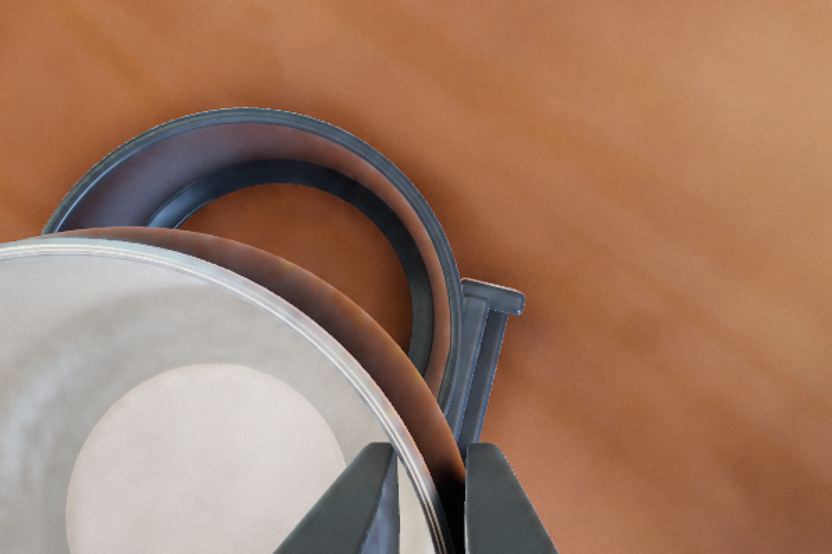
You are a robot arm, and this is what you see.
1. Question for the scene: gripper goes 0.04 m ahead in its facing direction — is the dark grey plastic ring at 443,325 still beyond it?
Yes.
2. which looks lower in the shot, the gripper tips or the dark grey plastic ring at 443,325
The gripper tips.
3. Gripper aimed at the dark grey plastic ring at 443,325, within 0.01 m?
No.
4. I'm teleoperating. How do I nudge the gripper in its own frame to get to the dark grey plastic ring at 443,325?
0.001 m to the left, then 0.020 m down, then 0.063 m forward.
